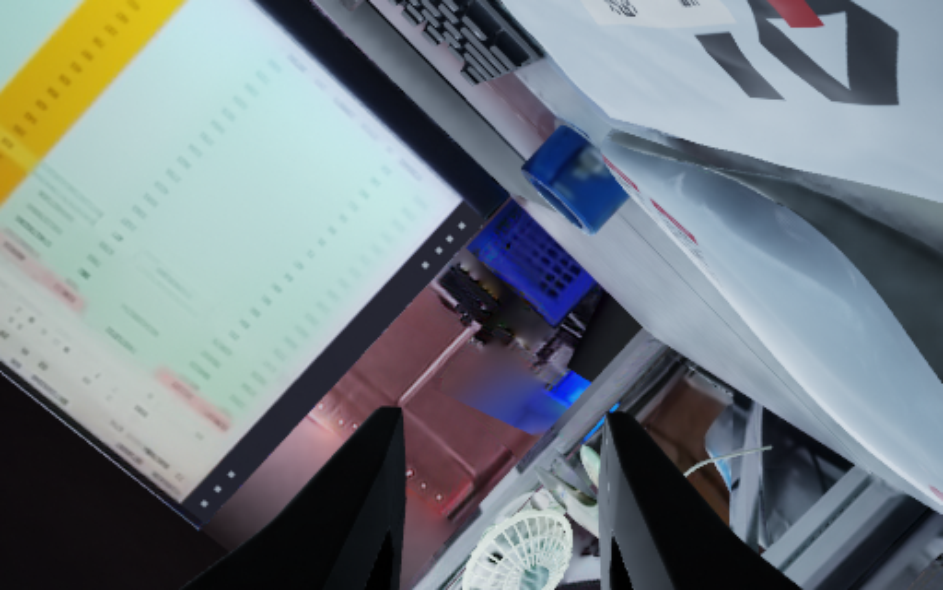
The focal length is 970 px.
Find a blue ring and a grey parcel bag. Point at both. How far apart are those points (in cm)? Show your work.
Blue ring: pixel (582, 179), depth ~ 69.0 cm
Grey parcel bag: pixel (846, 277), depth ~ 37.2 cm
Difference across the image ~ 10.0 cm
Depth difference = 69.0 - 37.2 = 31.8 cm
Distance = sqrt(difference across the image**2 + depth difference**2) = sqrt(10.0**2 + 31.8**2) = 33.3 cm
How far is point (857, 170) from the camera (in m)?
0.293
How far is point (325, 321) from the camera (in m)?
0.689
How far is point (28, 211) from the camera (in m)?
0.651
